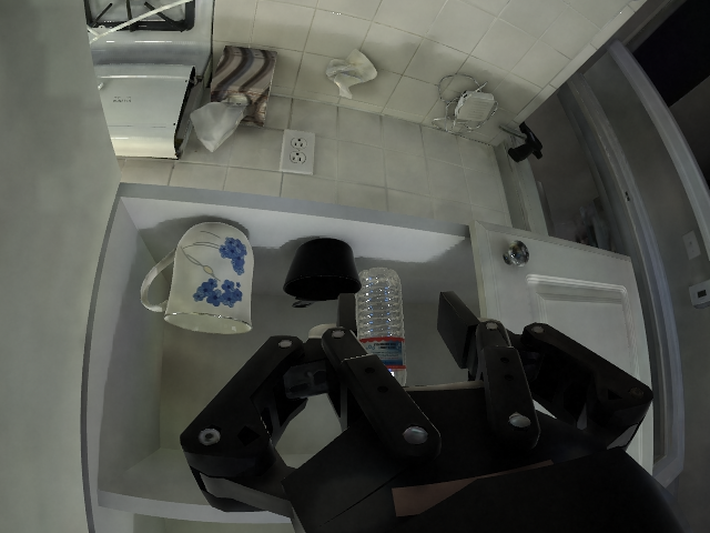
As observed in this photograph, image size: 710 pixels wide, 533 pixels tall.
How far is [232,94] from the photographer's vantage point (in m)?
0.561

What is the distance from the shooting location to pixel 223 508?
7.2 cm

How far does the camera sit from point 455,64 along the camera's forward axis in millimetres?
640

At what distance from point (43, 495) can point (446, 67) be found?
87.1 centimetres

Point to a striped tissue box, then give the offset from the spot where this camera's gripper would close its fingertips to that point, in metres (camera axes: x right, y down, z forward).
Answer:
(233, 78), offset (-0.246, -0.370, 0.379)

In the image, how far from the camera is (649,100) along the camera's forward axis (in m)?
1.078

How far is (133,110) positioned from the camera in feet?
1.570

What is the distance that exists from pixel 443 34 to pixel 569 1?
0.915ft

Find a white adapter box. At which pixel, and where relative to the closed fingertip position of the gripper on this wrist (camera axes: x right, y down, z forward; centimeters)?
[479,101], offset (26.8, -40.1, 52.9)

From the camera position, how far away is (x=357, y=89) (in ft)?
2.357

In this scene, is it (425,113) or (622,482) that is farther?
(425,113)

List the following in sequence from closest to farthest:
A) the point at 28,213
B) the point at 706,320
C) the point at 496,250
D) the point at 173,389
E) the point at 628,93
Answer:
the point at 28,213 → the point at 496,250 → the point at 173,389 → the point at 706,320 → the point at 628,93

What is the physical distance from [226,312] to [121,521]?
25.9cm

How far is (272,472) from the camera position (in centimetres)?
7.1

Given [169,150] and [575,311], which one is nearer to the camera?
[575,311]

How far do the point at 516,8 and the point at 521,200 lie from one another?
0.509 metres

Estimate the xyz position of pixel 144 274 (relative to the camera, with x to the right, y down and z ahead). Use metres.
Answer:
(-0.261, 0.010, 0.374)

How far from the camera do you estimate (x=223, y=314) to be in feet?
0.927

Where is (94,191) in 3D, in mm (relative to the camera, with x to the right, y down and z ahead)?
(-197, -57, 205)

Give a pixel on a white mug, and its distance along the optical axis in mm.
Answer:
(201, 283), 285 mm

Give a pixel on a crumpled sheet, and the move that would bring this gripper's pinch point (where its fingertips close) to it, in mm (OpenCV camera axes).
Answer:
(346, 74), offset (-38, -433, 496)

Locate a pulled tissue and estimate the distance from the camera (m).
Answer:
(214, 121), 0.563 m

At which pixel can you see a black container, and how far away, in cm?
(320,260), 35.2 cm
